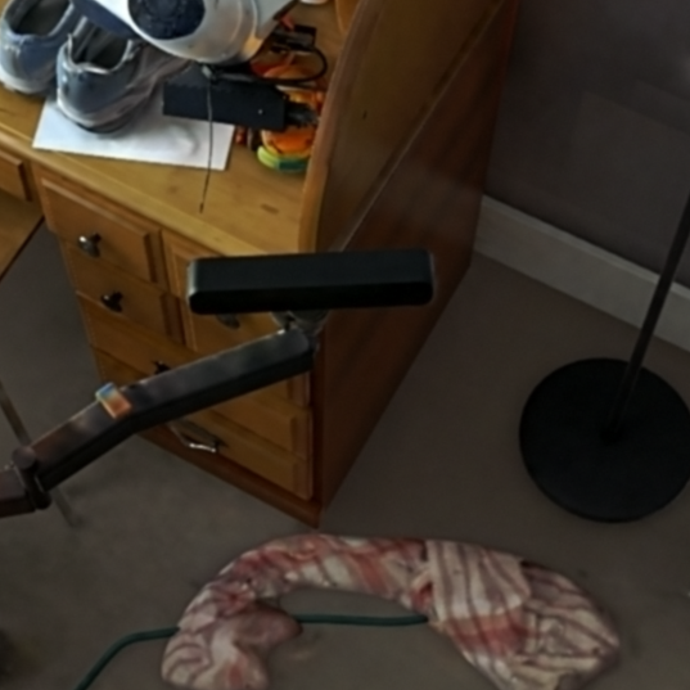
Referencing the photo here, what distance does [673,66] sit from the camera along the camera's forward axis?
1.943 metres

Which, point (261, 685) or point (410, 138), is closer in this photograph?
point (410, 138)

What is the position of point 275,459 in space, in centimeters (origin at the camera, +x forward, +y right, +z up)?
(211.2, -9.4, -15.4)

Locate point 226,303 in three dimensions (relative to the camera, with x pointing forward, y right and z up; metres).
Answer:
(1.090, -0.082, 0.029)

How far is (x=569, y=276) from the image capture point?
7.941 feet

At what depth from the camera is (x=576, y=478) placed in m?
2.298

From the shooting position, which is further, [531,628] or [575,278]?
[575,278]

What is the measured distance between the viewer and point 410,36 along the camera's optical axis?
1.562 m

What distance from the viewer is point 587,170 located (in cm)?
220.4

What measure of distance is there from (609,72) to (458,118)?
0.235 m

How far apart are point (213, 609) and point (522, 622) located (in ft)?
1.410

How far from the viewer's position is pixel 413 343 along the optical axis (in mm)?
2329

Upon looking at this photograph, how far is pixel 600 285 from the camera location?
7.866 feet

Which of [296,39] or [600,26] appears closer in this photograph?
[296,39]

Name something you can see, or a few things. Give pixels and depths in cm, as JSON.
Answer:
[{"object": "striped towel", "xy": [540, 635], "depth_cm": 218.9}]

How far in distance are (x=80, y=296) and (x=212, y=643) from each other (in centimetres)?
53.0

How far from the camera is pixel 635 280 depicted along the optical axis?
7.673 ft

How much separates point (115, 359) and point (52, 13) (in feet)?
1.820
